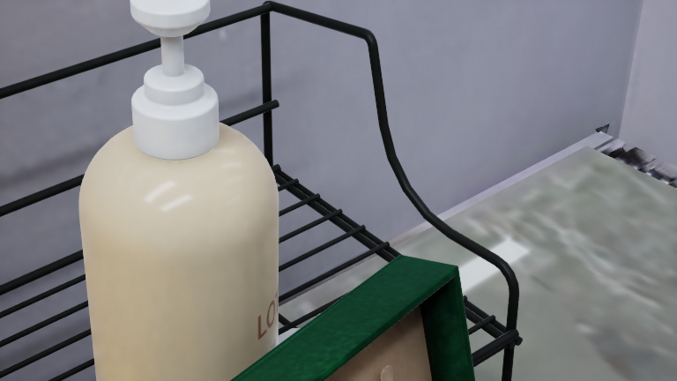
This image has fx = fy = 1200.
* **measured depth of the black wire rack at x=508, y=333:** 0.557 m
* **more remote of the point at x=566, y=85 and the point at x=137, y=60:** the point at x=566, y=85
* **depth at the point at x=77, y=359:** 0.716 m
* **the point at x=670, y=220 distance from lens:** 0.902 m
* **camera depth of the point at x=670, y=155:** 1.034 m
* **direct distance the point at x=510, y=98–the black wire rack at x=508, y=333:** 0.395 m
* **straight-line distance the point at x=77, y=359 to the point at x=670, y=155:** 0.561 m
